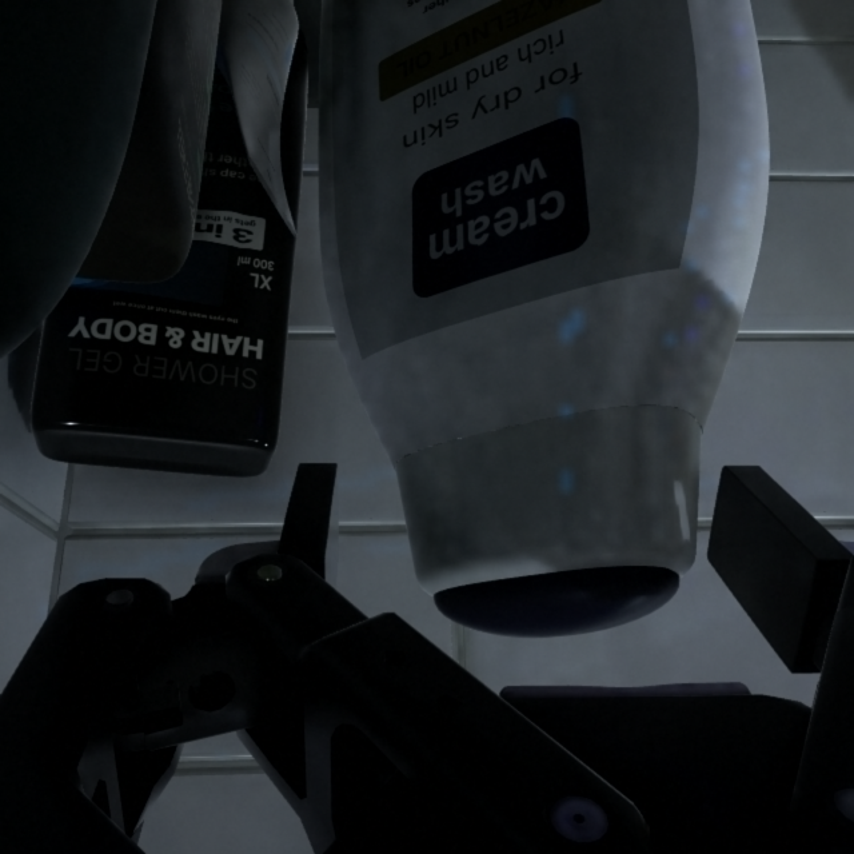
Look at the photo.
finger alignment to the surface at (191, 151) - 6.9 cm to the left, 6.5 cm up.
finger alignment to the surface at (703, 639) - 7.7 cm to the right, 9.1 cm down.
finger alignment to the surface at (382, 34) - 2.6 cm to the left, 9.0 cm up.
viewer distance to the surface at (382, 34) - 19.9 cm.
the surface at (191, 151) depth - 18.8 cm.
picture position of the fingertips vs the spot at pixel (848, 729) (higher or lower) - Higher.
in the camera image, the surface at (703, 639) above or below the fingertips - Below.
